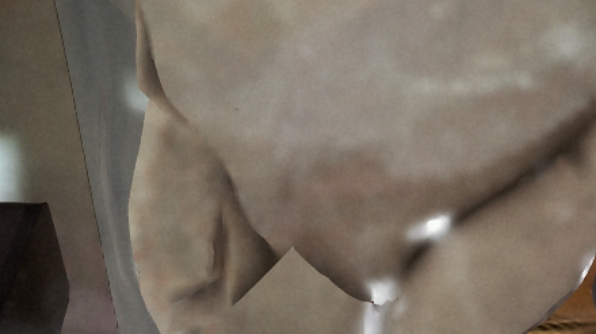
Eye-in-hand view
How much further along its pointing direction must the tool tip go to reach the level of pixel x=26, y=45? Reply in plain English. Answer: In the gripper's forward direction, the gap from the tips to pixel x=26, y=45 measures 1.7cm.
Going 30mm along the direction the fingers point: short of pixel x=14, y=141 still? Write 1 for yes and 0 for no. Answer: 0
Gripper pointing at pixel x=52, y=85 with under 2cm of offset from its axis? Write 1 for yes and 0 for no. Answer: 0
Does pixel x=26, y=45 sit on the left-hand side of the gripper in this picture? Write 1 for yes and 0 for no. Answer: 1
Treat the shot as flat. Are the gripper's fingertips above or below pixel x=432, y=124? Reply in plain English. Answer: In the shot, the gripper's fingertips are below pixel x=432, y=124.
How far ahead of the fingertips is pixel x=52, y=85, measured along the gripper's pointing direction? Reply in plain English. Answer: The axial distance from the jaws to pixel x=52, y=85 is 1.7cm.
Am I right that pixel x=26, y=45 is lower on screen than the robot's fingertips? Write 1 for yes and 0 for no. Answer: 0.
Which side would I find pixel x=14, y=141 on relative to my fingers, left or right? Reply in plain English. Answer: Horizontally, pixel x=14, y=141 is offset from the gripper to the left.
